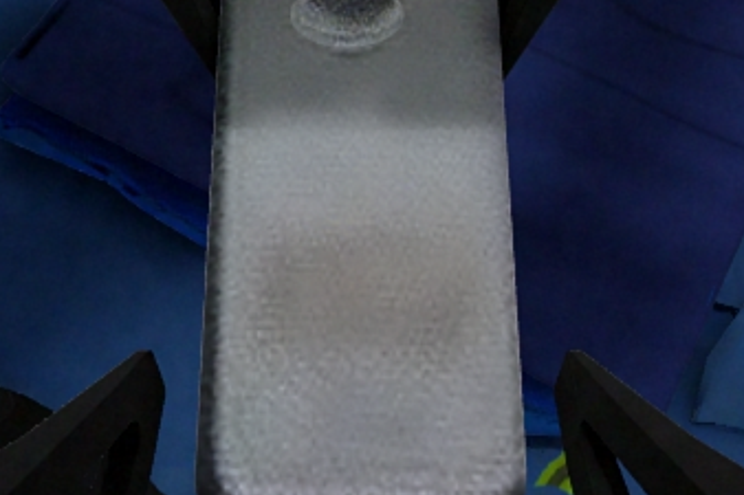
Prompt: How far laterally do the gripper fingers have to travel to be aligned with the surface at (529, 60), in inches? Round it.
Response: Just about 3 in right.

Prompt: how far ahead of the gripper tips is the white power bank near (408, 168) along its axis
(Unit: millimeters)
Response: Estimated 33 mm.

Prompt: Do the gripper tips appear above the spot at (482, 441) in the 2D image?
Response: Yes.

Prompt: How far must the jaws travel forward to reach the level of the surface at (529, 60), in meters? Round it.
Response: Around 0.21 m to go.

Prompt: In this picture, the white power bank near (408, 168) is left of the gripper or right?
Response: I'm going with right.

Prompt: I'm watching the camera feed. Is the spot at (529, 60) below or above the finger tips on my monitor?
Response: In the camera image, the spot at (529, 60) is above the finger tips.

